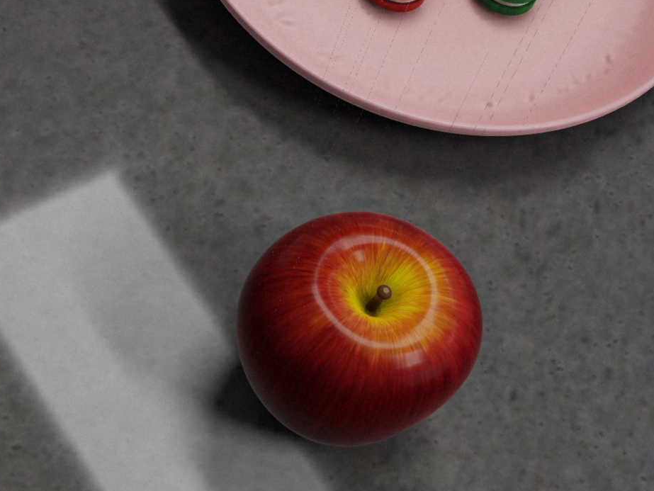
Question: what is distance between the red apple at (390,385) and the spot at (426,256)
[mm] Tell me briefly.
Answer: Estimated: 49 mm.

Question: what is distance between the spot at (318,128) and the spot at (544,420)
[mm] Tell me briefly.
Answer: Estimated: 148 mm.

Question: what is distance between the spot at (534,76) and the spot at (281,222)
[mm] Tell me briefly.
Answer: Estimated: 132 mm.

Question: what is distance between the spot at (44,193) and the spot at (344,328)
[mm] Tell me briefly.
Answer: Estimated: 151 mm.

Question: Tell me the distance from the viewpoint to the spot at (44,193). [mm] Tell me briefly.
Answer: Roughly 731 mm from the viewpoint.

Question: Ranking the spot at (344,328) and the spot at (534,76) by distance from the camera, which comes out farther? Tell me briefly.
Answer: The spot at (534,76).

